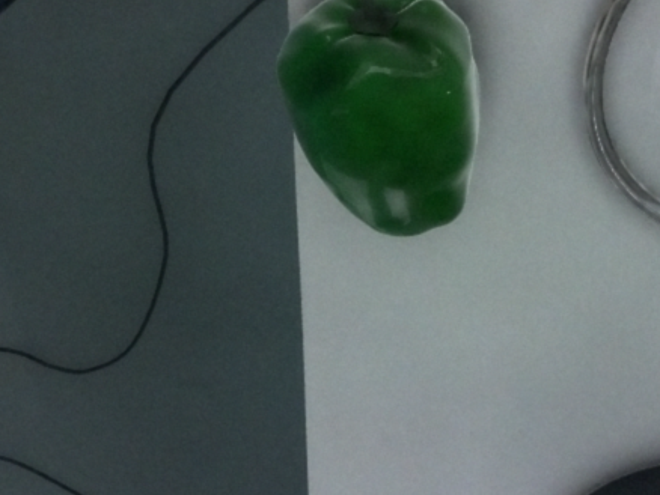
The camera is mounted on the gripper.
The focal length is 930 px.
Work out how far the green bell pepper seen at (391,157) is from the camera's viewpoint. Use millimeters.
~331mm.
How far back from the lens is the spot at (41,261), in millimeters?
~1424mm.
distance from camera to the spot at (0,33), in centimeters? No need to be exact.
~122cm.
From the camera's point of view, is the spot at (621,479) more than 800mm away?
No.
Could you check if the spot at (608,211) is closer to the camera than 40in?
Yes.
